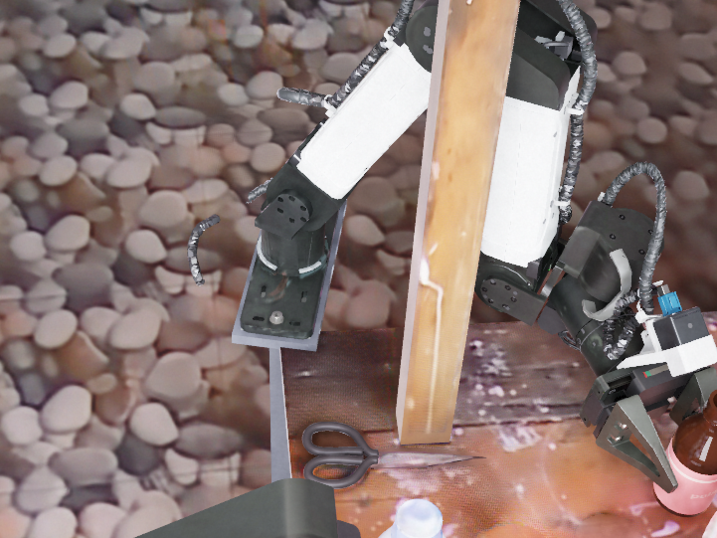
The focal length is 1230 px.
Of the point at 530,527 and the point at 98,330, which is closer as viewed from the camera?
the point at 530,527

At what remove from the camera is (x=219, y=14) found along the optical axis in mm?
2743

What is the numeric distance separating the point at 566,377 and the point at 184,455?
926 mm

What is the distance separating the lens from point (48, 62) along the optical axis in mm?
2597

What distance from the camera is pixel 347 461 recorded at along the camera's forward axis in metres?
1.061

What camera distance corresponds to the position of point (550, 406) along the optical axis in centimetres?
112.0

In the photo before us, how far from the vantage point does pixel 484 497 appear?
104.9cm

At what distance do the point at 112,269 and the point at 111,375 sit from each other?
0.243m

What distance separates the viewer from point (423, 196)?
89.0cm

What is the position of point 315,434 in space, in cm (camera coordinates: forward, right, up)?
(108.8, -3.8, -14.6)

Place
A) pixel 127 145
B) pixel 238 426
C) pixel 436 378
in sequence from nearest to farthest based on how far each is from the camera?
pixel 436 378 < pixel 238 426 < pixel 127 145

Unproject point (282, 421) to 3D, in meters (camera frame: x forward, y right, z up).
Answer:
(1.381, -0.085, -0.171)

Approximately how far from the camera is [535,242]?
1019 mm

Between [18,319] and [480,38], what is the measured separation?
150.1 centimetres

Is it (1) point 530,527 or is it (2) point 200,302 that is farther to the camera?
(2) point 200,302

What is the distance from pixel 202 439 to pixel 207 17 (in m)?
1.145

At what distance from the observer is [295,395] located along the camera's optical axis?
1.117 meters
